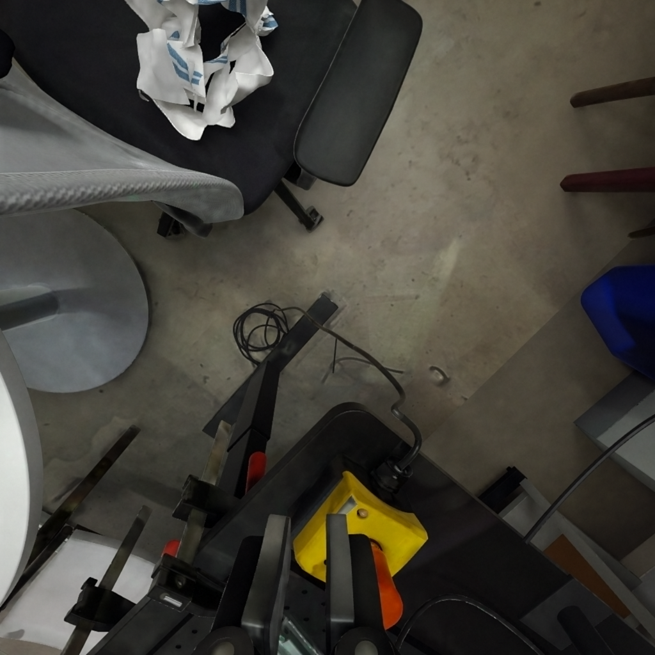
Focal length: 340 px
Query: Tell me the distance from the camera to the spot at column 631, row 427.
A: 63.5 centimeters B: 111.5 centimeters
Result: B
Query: Has the spot at column 612, row 405 got more than 93 centimeters of space between it and the camera?
A: Yes B: No
Result: A
Query: Less than 200 centimeters between the lens and the spot at column 516, row 509?
A: Yes B: No
Result: A
Query: Next, the distance between the spot at column 304, row 616 and the white cloth located at column 166, row 23.
A: 47.8 centimeters B: 74.6 centimeters
Result: B
Query: Work out how far the white cloth located at column 166, row 23 is from the camera's viewpoint.
A: 94.5 centimeters B: 187.8 centimeters C: 47.6 centimeters D: 24.0 centimeters
Result: C
Query: How much distance separates the camera from the spot at column 329, row 361?
A: 181.2 centimeters B: 114.6 centimeters
Result: B
Query: what depth is the spot at column 595, row 61 at
A: 32.6 centimeters B: 95.1 centimeters C: 19.1 centimeters D: 55.7 centimeters
Result: B
